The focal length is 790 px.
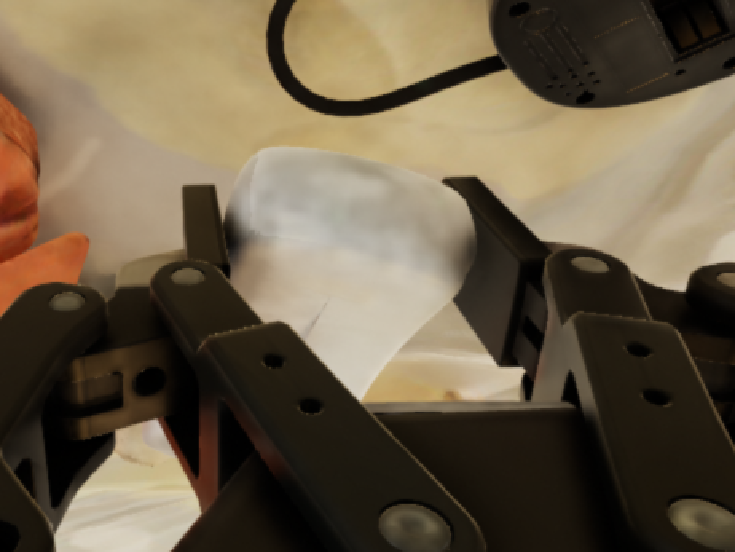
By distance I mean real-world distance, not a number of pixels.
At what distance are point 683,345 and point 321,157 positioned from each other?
68mm

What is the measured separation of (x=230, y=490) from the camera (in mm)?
86

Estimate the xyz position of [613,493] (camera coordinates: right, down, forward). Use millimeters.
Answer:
(22, 21, 87)

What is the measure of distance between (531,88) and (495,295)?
128mm

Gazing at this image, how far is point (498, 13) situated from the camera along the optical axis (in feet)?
0.74

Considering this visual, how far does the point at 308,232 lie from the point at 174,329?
1.57 inches

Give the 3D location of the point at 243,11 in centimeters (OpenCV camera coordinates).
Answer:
(-4.1, -8.5, 24.7)

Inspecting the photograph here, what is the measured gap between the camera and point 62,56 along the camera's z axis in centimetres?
25.5

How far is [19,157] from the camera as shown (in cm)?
23.6

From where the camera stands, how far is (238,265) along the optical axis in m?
0.15

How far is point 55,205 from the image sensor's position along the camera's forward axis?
1.050ft

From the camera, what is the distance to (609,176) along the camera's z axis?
1.179ft

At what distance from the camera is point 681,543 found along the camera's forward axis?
0.08m

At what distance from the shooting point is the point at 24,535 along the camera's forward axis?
0.233 feet

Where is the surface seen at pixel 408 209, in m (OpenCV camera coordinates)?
(0.005, -0.012, 0.148)
